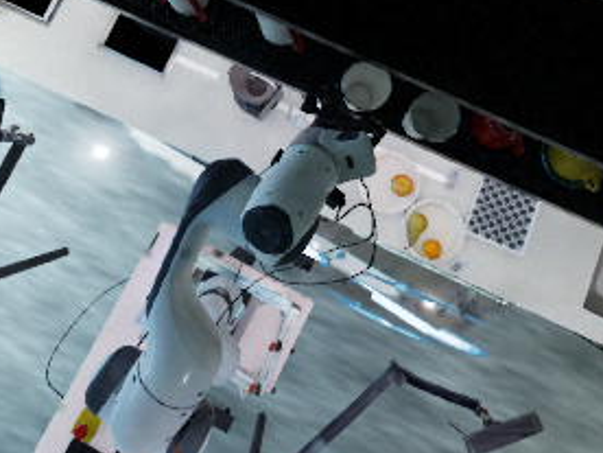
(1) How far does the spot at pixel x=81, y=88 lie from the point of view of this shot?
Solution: 1.42 m
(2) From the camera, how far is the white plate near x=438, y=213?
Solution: 1.45 m
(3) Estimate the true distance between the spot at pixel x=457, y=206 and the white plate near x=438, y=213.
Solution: 0.07 m
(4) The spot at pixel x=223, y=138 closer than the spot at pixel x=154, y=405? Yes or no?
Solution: no
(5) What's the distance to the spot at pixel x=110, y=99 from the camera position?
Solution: 1.42 m
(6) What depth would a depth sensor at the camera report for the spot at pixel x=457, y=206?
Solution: 1.45 m
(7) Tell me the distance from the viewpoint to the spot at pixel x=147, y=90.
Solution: 1.41 m
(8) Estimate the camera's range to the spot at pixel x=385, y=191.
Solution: 1.44 m
